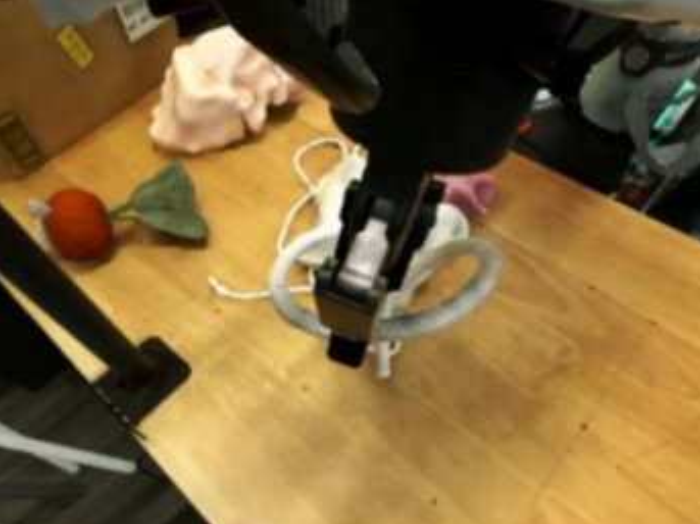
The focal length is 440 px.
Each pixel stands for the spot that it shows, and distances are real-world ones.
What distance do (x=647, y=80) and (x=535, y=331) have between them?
1.781 feet

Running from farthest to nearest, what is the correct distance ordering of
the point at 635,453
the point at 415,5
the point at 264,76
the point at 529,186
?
the point at 264,76
the point at 529,186
the point at 635,453
the point at 415,5

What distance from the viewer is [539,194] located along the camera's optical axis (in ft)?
1.974

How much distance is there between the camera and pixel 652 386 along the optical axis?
1.439ft

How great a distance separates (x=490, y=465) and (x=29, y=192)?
0.678 metres

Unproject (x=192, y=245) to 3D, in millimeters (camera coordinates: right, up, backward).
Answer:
(-201, 15, -544)

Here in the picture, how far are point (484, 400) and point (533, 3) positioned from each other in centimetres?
37.0

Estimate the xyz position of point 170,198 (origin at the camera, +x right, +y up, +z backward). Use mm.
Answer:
(-227, 73, -545)

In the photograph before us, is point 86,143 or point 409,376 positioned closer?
point 409,376

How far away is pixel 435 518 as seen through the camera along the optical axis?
1.171 ft

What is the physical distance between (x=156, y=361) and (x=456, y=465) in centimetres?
31.6

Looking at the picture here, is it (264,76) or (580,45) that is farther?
(580,45)

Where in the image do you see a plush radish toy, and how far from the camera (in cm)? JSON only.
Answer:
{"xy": [72, 227], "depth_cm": 47.8}

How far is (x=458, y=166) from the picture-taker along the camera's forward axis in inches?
6.19

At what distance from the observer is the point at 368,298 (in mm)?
156

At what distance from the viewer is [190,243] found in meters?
0.546

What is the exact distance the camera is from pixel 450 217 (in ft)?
1.665

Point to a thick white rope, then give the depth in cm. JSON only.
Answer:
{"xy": [478, 249], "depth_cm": 29.0}

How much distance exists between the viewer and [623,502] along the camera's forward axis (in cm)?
37.0
